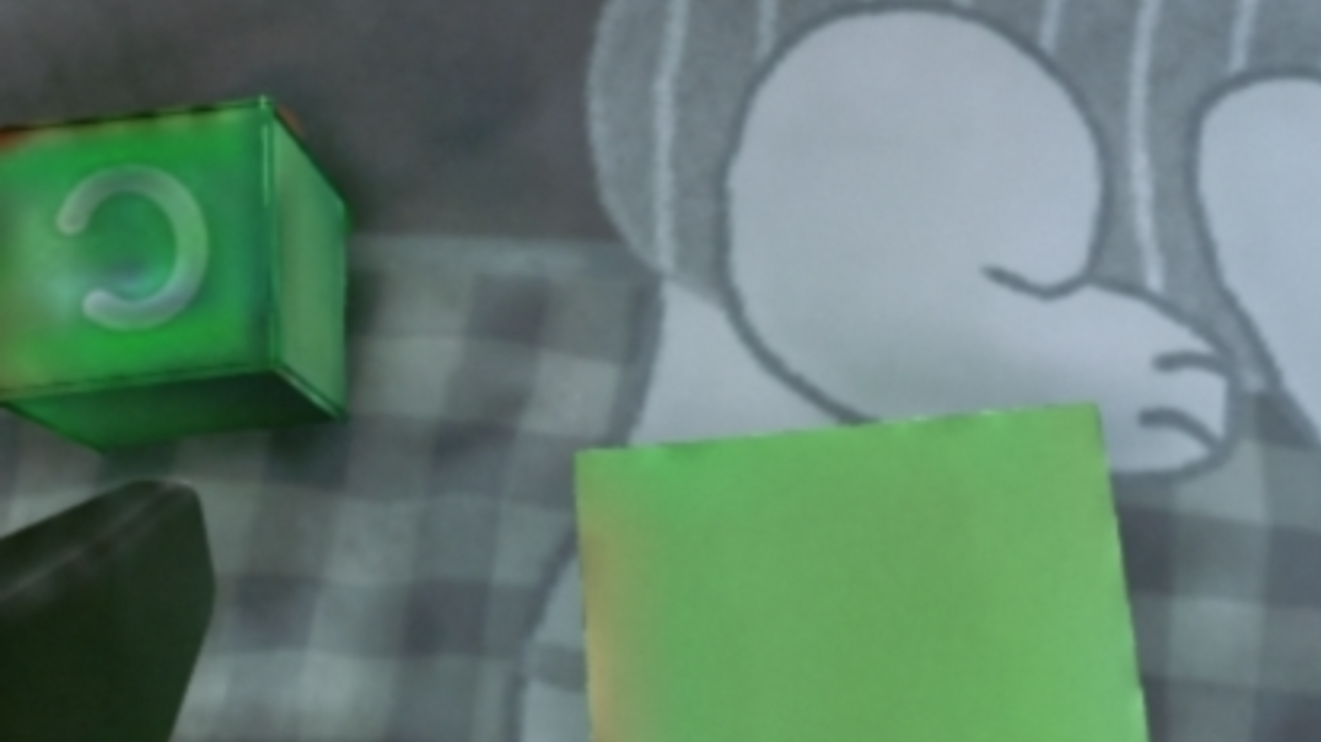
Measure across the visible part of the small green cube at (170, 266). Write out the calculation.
Actual span ≈ 3.9 cm
Edges: (153, 111), (189, 436)
Span in the image = √((189 − 153)² + (436 − 111)²) = 327 px
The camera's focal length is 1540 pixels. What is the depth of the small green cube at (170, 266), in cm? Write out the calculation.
Depth = focal length × actual span ÷ span in the image = 1540 × 3.9 ÷ 327 = 18.4 cm
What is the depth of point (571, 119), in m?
0.20
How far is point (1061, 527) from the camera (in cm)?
14.2
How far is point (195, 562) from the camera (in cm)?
10.9
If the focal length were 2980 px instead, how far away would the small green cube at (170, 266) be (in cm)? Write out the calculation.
Depth = focal length × actual span ÷ span in the image = 2980 × 3.9 ÷ 327 = 35.5 cm
